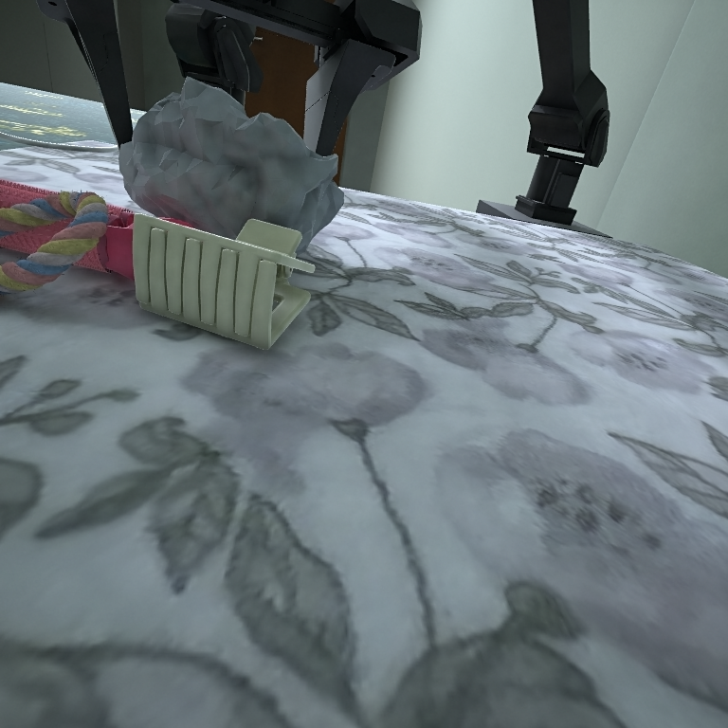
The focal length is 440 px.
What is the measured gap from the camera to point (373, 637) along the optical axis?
7.0cm

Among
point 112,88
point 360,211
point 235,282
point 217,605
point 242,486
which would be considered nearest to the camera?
point 217,605

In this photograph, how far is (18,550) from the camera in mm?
71

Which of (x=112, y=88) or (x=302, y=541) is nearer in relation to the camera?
(x=302, y=541)

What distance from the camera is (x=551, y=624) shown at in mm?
78

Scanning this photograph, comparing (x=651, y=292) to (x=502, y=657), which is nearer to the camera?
(x=502, y=657)

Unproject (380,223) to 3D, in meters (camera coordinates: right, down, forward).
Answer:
(0.013, -0.114, 0.360)

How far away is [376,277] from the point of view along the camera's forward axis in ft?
0.763

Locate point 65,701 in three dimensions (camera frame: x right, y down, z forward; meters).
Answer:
(-0.038, 0.043, 0.056)

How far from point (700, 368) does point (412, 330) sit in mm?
139

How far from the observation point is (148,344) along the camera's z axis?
0.436 ft

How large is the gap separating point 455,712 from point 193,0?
27.7 cm

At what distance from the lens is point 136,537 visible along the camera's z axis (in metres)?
0.077

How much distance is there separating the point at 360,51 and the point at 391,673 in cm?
25.1

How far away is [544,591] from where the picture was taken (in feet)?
0.273

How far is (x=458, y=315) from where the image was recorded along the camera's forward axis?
20.6 cm

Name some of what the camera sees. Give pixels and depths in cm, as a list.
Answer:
- rainbow hair tie (33,214): 15.4 cm

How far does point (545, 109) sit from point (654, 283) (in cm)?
29.3
